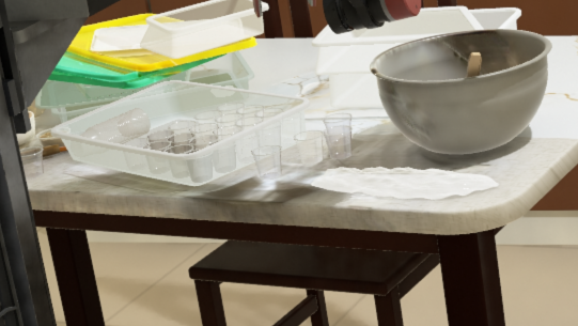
What's the depth to the translucent box seen at 234,10? (Unit: feet)
=> 9.0 feet
what is distance of the white plastic lid seen at 134,36 to the camera
(Unit: feet)
=> 9.1 feet
How far is the white plastic bag seen at 394,181 from where the picture was taken? (Unit: feet)
=> 7.1 feet
How far does the camera sit from the grey metal container seen at 433,89? (Unit: feet)
=> 7.2 feet
If I'm looking through this camera, how far away is the surface at 356,251? (Unit: feet)
=> 9.7 feet
Which is nearer in depth, the surface at 448,301 or the surface at 303,10?
=> the surface at 448,301
